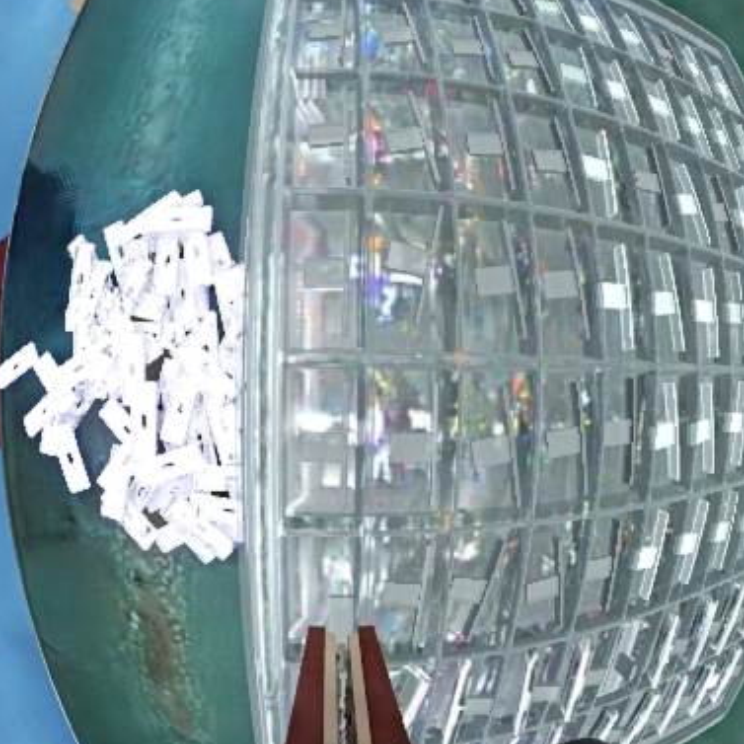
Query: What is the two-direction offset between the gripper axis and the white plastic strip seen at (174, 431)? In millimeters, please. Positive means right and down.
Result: [-74, -40]
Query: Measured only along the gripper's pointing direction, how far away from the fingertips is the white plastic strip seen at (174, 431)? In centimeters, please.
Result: 10.6
